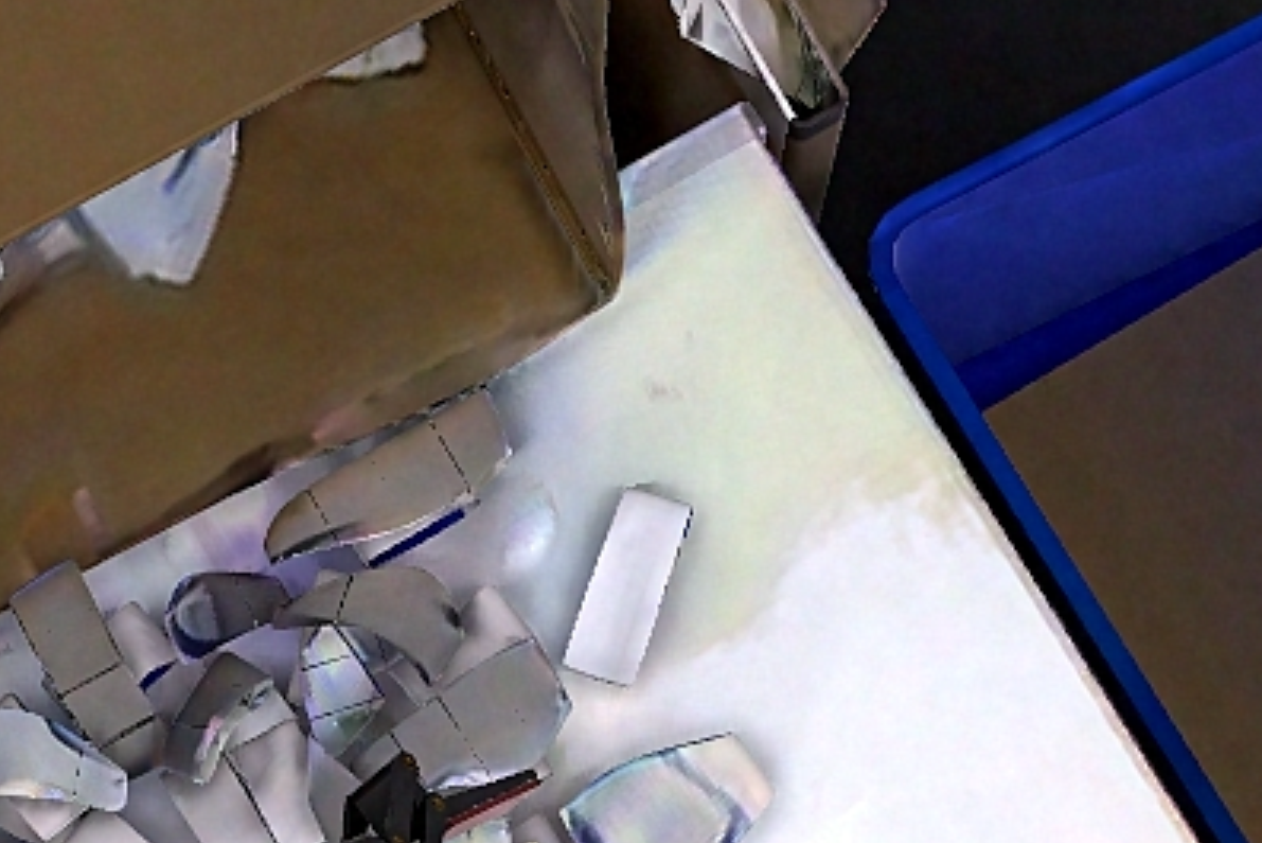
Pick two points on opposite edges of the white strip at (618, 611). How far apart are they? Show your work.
Physical span: about 8.4 cm
Edges: (594, 680), (660, 496)
Span in pixels = sqrt((660 - 594)^2 + (680 - 496)^2) = 195 px
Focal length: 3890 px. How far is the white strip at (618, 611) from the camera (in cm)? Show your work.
Distance from the camera = focal length * physical span / span in pixels = 3890 * 8.4 / 195 = 167.6 cm
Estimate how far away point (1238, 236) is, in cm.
211.2
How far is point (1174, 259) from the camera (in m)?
2.10
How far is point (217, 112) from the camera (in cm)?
128.1
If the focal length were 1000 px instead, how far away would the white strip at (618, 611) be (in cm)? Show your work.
Distance from the camera = focal length * physical span / span in pixels = 1000 * 8.4 / 195 = 43.1 cm
